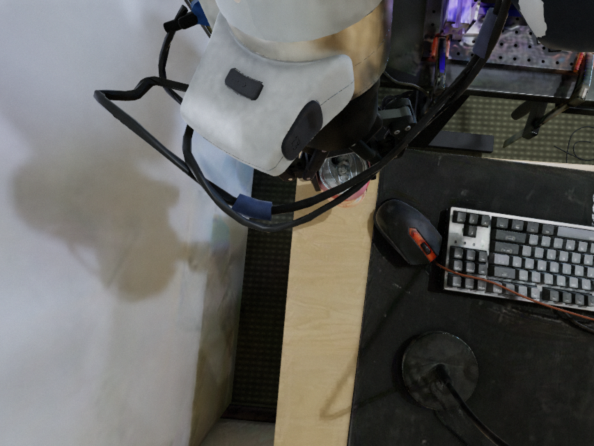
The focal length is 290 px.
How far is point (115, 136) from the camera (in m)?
0.520
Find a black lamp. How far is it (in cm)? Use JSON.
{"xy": [431, 357], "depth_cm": 45.2}
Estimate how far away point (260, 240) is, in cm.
125.7
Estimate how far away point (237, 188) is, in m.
1.102
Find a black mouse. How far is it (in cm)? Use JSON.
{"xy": [413, 240], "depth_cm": 44.5}
